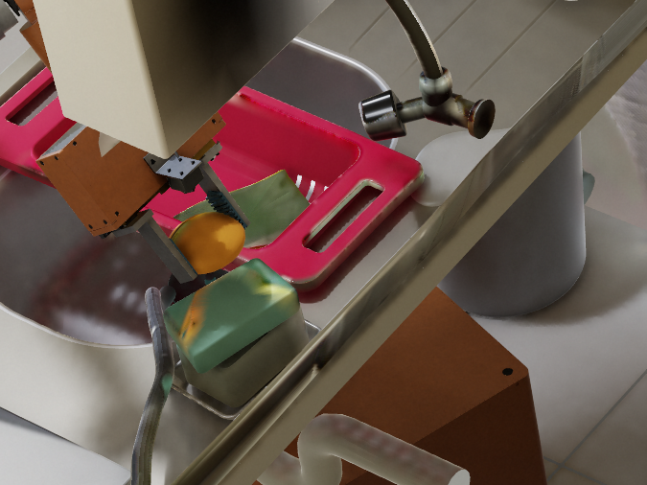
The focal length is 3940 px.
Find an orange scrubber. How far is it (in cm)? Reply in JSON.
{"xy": [206, 234], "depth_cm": 356.2}
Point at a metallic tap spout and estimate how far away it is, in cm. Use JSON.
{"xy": [421, 35], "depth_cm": 364.6}
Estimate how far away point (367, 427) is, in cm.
393.4
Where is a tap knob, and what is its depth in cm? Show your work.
Location: (383, 129)
Edge pixels: (376, 95), (388, 138)
Apparent size = √((388 - 376)² + (138 - 95)²) = 45 px
True size ≈ 4.3 cm
Depth = focal length · true size / apparent size = 3940 · 4.3 / 45 = 376.5 cm
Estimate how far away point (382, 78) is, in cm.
390.2
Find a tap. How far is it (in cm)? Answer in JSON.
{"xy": [431, 100], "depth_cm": 368.6}
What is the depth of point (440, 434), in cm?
455.7
